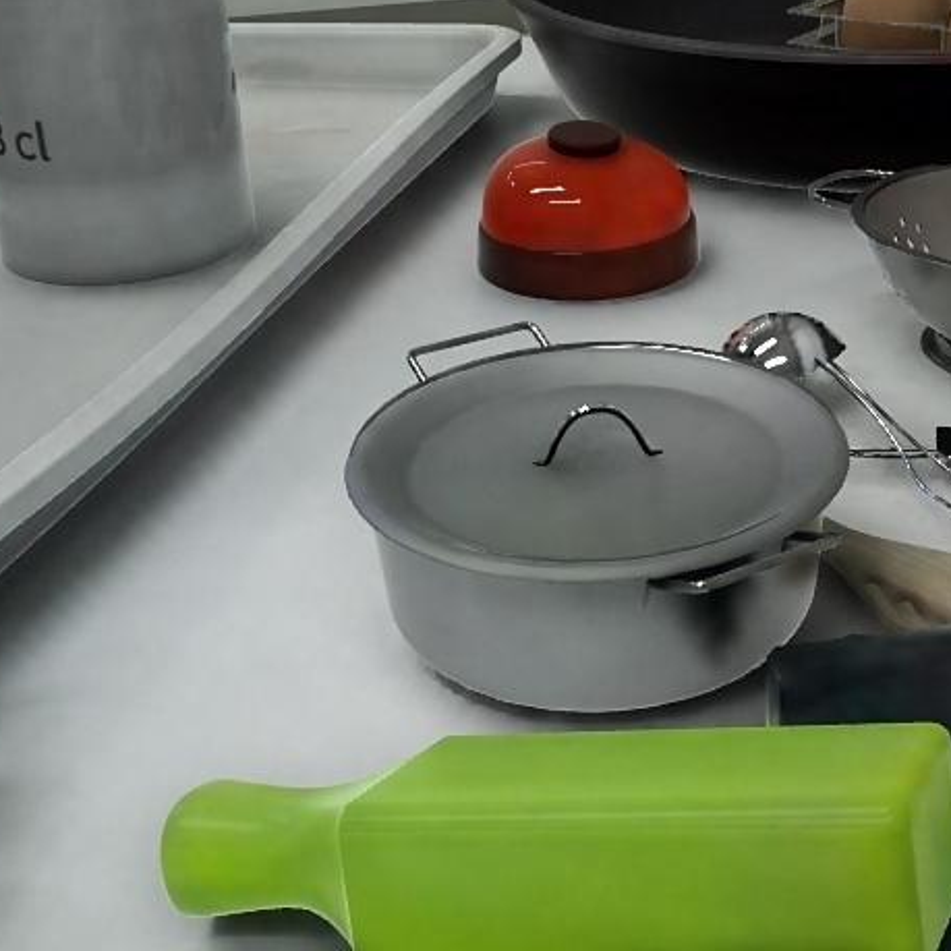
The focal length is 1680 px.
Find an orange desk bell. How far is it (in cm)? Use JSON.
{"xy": [612, 243], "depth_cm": 50.5}
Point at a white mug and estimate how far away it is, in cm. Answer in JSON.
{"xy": [112, 139], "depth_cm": 50.2}
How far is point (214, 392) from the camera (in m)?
0.46
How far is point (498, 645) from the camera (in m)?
0.31
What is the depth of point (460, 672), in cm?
31.8
